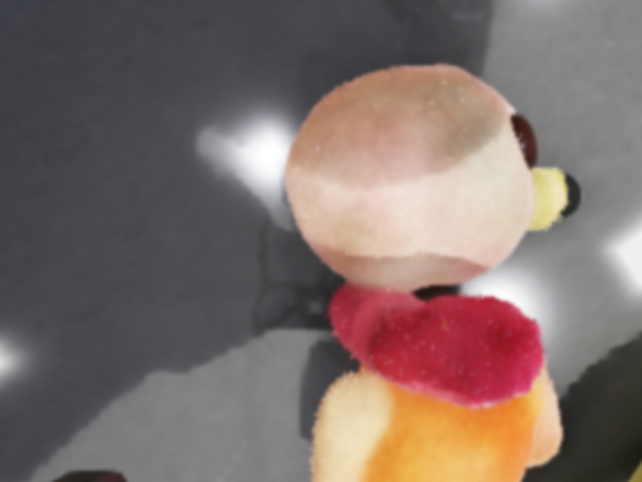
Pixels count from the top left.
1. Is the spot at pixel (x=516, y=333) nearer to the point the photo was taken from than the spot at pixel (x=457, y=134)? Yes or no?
yes
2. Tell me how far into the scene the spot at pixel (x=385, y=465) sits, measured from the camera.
roughly 15.1 centimeters
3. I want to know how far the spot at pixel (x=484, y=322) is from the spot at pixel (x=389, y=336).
roughly 3.0 centimeters
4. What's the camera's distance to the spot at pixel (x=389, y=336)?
roughly 14.8 centimeters
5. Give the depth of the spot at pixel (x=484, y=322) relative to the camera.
roughly 13.1 centimeters
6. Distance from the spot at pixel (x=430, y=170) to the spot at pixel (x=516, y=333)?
roughly 5.3 centimeters
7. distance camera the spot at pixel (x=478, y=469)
roughly 14.4 centimeters
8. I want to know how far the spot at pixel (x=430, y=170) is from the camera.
roughly 14.7 centimeters
